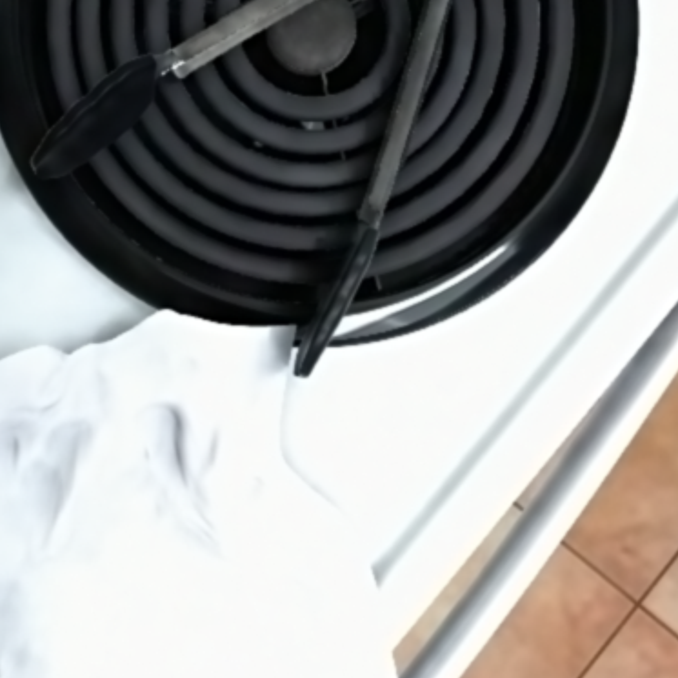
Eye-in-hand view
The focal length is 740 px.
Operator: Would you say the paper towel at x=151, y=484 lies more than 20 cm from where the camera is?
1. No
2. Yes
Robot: 2
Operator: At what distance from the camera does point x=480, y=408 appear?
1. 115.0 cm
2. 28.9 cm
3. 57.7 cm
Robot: 2
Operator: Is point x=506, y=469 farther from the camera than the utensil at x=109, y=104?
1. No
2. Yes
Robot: 2
